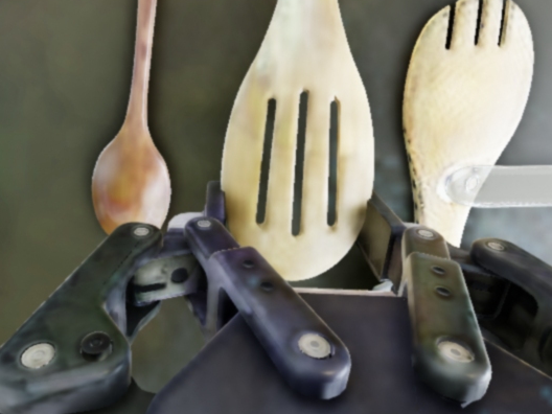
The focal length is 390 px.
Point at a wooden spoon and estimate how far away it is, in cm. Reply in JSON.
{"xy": [136, 181], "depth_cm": 19.8}
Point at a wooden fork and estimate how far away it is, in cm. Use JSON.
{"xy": [440, 94], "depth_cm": 19.4}
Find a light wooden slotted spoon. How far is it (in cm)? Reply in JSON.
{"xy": [302, 23], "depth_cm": 14.9}
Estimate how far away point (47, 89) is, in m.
0.203
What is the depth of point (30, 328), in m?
0.075
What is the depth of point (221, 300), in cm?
9.7
